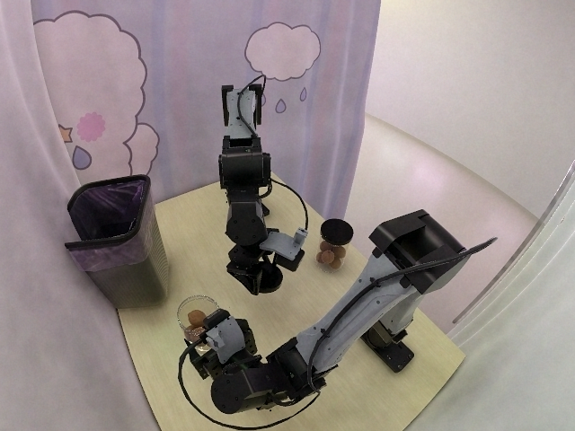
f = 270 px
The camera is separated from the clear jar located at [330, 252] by 69.5 centimetres.
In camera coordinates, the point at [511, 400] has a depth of 19.3 centimetres.
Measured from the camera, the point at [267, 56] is 87.2 centimetres away.
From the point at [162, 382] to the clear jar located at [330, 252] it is 52.4 centimetres.
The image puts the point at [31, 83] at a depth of 36.4 centimetres.
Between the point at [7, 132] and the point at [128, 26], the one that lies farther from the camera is the point at [128, 26].
